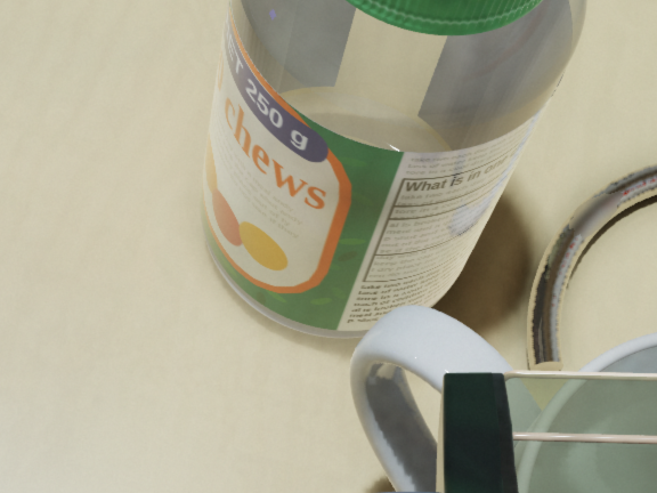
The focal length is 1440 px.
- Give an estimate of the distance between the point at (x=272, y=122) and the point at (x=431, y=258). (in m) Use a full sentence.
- Between the point at (x=272, y=122) and the point at (x=431, y=258), the distance is 0.065 metres.
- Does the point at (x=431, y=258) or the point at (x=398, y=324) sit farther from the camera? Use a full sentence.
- When the point at (x=431, y=258) and the point at (x=398, y=324) are compared by camera distance, the farther is the point at (x=431, y=258).
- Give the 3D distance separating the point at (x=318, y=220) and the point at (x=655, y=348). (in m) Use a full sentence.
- The point at (x=318, y=220) and the point at (x=655, y=348) are 0.094 metres apart.
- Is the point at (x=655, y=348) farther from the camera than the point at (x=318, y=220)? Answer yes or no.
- No.
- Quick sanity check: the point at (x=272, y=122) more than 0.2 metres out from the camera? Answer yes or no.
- Yes.
